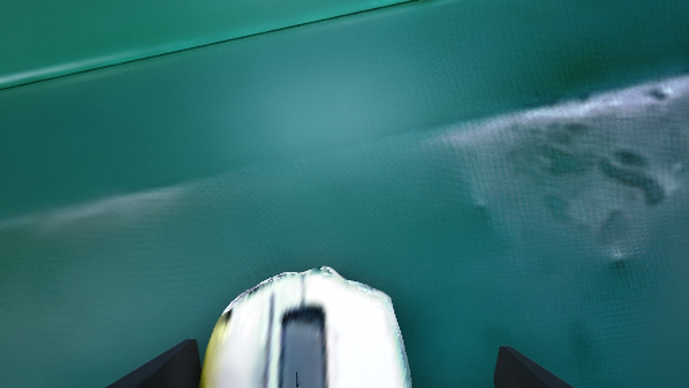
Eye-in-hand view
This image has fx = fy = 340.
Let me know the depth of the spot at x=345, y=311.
It's about 10.9 cm away.
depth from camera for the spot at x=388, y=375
Its depth is about 10.0 cm.
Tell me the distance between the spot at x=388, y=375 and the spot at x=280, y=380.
Estimated: 3.2 cm.
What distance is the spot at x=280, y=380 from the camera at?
Roughly 9.7 cm.
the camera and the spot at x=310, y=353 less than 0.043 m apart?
No.
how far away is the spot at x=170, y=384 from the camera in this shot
Close to 8.5 cm.
